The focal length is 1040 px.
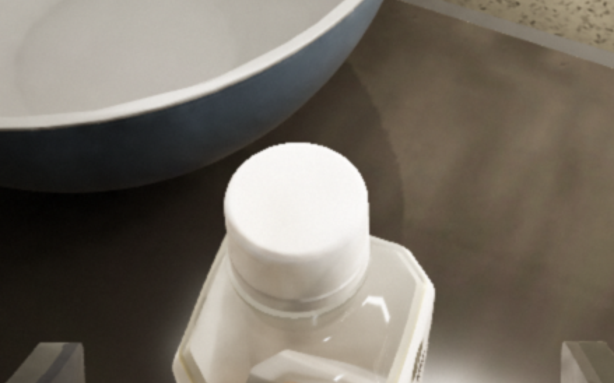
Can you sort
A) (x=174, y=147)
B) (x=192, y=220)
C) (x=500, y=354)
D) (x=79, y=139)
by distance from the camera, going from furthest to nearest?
(x=192, y=220), (x=500, y=354), (x=174, y=147), (x=79, y=139)

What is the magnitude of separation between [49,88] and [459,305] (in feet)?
0.752

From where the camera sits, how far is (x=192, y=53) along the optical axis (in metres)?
0.528

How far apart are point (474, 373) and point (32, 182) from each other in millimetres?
191

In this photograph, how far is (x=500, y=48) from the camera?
527mm

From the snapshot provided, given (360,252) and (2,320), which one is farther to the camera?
(2,320)

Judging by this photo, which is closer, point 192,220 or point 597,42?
point 192,220

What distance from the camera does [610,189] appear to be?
18.68 inches

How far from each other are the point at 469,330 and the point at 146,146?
0.529 feet

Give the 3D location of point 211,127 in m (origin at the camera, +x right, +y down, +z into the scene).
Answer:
(-0.034, -0.023, 0.373)

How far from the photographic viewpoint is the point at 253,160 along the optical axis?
22.2 cm

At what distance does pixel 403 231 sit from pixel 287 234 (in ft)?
0.848

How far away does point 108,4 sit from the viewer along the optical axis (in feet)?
1.802

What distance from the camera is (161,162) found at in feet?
1.268

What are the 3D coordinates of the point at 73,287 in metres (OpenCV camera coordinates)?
(-0.101, 0.042, 0.456)

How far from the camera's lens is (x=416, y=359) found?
10.25 inches

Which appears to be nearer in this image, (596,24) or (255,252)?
(255,252)

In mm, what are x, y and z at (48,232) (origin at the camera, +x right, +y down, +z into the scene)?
(-116, 19, 472)

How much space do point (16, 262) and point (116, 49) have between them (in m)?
0.127

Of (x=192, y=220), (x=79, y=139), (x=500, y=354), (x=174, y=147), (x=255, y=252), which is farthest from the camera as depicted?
(x=192, y=220)

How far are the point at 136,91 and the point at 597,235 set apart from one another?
23.2 cm

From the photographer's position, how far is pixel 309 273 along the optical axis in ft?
0.700

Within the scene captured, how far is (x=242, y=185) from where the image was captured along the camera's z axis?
0.219 meters
